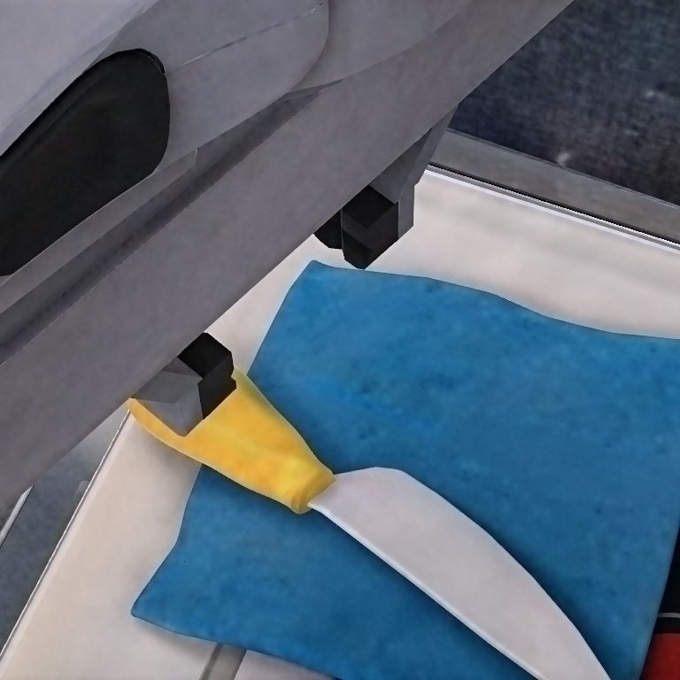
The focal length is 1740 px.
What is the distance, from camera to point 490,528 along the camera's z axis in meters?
0.398

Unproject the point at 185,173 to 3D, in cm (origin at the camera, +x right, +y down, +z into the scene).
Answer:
(-2.4, -2.6, 26.7)

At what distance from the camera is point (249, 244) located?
0.956ft

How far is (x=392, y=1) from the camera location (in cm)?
22.6

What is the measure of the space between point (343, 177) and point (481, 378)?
0.126 metres

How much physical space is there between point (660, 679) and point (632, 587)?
2.1cm

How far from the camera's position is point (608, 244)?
1.495 ft

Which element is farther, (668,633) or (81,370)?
(668,633)

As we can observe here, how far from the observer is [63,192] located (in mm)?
213

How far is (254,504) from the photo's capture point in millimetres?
401

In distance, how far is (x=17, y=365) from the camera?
258 mm

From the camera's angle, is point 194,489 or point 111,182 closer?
point 111,182

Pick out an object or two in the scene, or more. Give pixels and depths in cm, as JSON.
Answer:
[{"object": "toy knife", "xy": [506, 603], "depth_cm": 37.9}]

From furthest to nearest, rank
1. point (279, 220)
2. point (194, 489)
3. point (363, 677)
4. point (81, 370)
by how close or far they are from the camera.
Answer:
point (194, 489), point (363, 677), point (279, 220), point (81, 370)

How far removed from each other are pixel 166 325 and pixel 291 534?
120 millimetres

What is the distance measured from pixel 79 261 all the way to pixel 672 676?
19.1 cm

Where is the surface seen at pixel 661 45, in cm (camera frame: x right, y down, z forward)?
(11.0, -10.1, 59.7)

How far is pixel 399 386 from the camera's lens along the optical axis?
0.416 m
